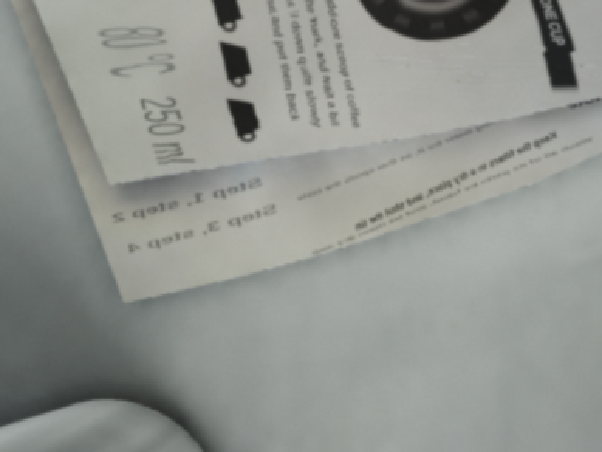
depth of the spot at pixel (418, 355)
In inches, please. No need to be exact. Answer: 8 in.
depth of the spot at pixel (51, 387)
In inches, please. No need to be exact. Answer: 8 in.
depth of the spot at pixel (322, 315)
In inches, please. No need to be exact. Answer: 8 in.
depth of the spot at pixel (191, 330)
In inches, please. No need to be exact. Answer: 8 in.
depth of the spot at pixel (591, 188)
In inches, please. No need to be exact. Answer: 8 in.
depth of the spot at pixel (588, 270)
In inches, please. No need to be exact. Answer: 7 in.
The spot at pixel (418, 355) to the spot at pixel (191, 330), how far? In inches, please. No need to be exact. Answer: 3 in.
